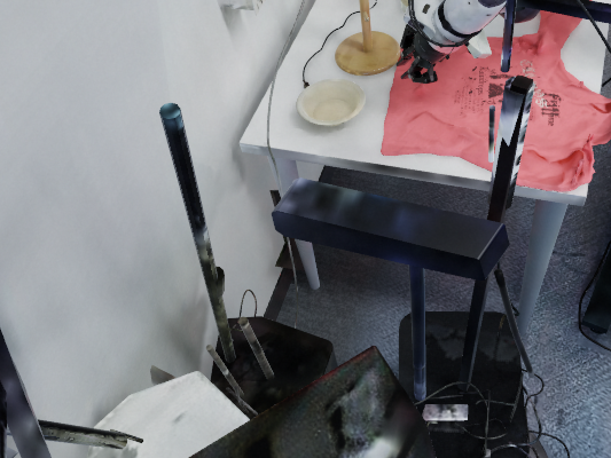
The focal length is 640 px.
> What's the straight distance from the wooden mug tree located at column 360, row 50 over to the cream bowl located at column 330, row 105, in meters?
0.2 metres
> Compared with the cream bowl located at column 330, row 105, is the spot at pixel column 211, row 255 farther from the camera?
no
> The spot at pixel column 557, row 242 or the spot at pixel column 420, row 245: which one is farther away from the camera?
the spot at pixel column 557, row 242
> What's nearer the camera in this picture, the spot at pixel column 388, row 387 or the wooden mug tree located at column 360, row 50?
the spot at pixel column 388, row 387
